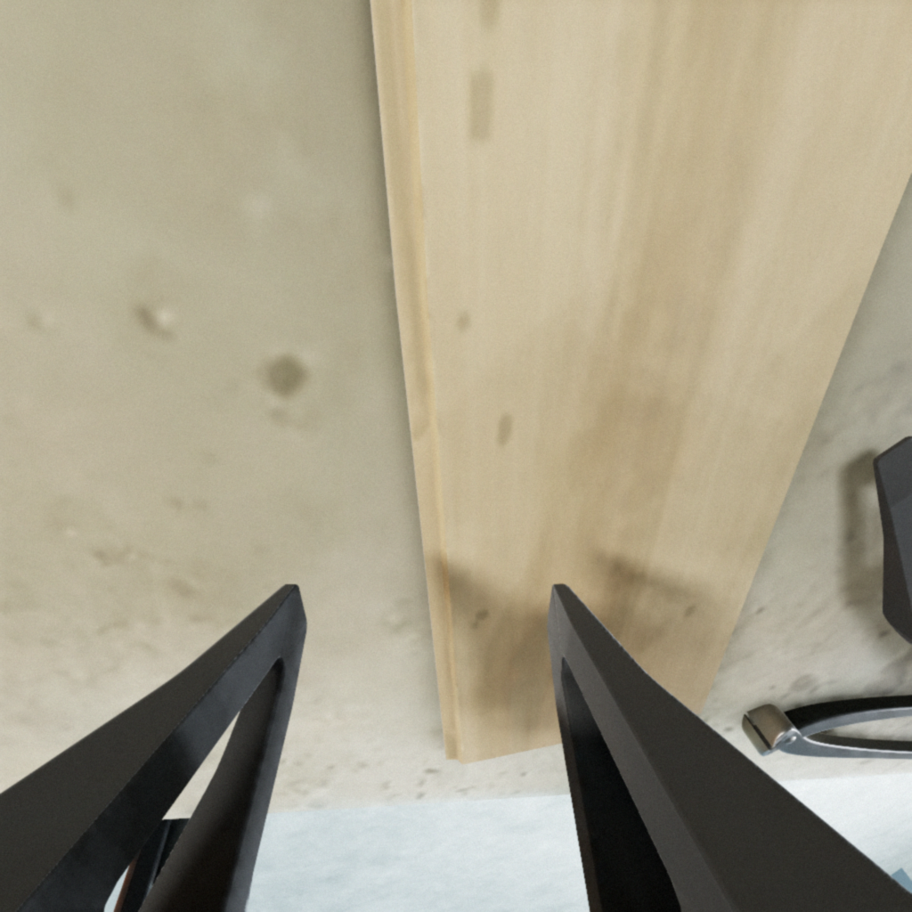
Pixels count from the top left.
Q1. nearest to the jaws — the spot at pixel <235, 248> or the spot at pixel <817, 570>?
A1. The spot at pixel <235, 248>.

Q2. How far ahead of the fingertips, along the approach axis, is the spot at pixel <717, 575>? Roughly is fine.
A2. About 8 centimeters.

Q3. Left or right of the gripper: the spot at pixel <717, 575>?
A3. Right.

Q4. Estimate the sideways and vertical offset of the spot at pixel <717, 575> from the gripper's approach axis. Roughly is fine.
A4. Right 12 centimeters and down 7 centimeters.

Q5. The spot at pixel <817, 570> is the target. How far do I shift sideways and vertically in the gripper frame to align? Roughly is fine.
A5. Right 19 centimeters and down 9 centimeters.

